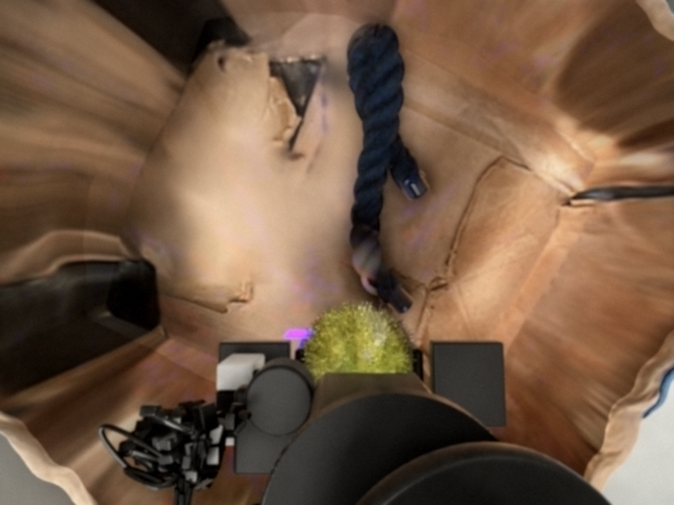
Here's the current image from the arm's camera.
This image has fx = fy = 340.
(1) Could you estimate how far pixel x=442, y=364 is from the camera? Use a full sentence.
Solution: The range from the camera to pixel x=442, y=364 is 122 millimeters.
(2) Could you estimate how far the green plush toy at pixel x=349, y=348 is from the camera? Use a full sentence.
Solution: The range from the camera to the green plush toy at pixel x=349, y=348 is 127 millimeters.
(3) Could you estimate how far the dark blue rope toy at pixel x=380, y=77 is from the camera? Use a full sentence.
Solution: The range from the camera to the dark blue rope toy at pixel x=380, y=77 is 169 millimeters.
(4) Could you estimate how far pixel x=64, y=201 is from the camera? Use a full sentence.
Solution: The range from the camera to pixel x=64, y=201 is 155 millimeters.
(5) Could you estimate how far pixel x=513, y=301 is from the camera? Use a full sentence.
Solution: The range from the camera to pixel x=513, y=301 is 214 millimeters.
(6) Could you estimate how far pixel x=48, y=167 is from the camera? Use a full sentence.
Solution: The range from the camera to pixel x=48, y=167 is 127 millimeters.
